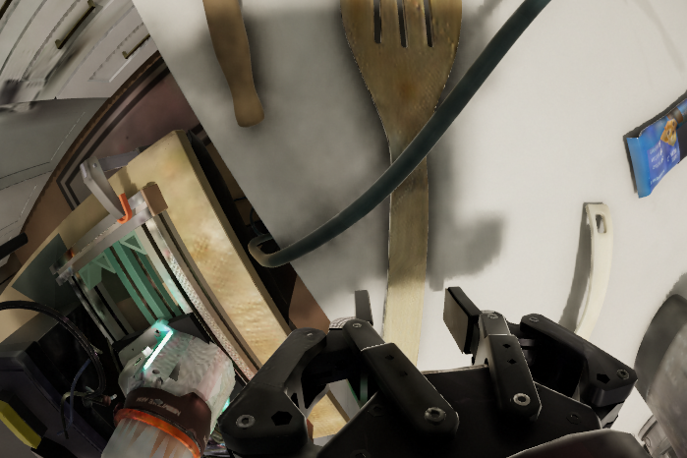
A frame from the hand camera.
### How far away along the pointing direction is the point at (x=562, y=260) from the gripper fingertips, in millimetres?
22 millimetres.

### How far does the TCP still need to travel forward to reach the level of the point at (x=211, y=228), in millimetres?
218 millimetres.

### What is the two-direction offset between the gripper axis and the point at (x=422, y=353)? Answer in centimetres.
Right 2.3 centimetres, down 5.7 centimetres.

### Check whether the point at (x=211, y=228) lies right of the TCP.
No.

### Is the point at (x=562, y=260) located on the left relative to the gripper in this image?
No.

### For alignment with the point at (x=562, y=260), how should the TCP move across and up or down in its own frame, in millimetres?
Right 123 millimetres, up 18 millimetres.

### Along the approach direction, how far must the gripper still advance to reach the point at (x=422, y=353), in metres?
0.031 metres.

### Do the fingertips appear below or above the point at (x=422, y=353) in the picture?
Above.

